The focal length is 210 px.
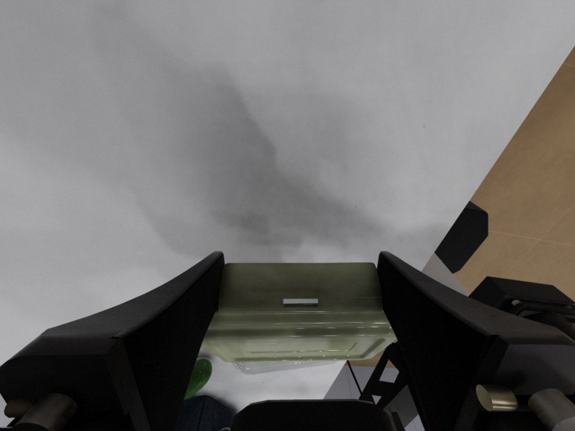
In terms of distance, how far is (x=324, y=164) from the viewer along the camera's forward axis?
0.604 feet

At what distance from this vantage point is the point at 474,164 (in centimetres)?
17.8

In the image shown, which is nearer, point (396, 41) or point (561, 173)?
point (396, 41)

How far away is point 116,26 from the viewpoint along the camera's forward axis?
0.452 feet

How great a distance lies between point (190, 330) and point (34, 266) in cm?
30.2

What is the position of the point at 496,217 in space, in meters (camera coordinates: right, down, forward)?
(1.150, -0.002, 1.057)

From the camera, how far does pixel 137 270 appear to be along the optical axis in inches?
10.38

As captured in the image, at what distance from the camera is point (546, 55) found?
132 mm

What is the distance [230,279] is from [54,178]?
0.21 m

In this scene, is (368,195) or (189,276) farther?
(368,195)

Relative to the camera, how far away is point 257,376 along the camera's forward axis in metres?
0.41

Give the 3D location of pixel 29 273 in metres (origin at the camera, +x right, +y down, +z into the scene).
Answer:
(-0.292, 0.063, 0.270)

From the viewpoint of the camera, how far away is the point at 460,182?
0.620 ft

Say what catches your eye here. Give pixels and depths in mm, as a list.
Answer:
- green lid [315, 329]: 116 mm

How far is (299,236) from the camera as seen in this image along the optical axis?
230 mm

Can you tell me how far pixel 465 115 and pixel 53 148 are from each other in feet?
1.12

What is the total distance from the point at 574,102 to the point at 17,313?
5.603ft

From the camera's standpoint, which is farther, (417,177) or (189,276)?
(417,177)
